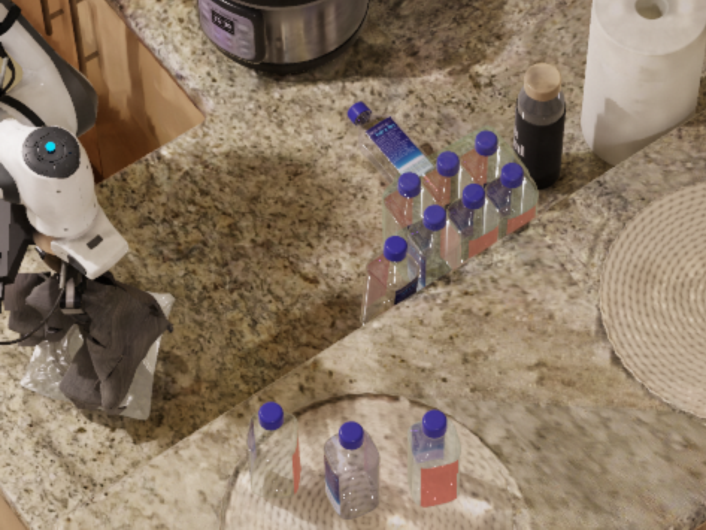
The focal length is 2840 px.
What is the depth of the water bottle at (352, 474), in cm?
361.5
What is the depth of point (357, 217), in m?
3.967
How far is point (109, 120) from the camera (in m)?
4.663
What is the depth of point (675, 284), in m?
3.779
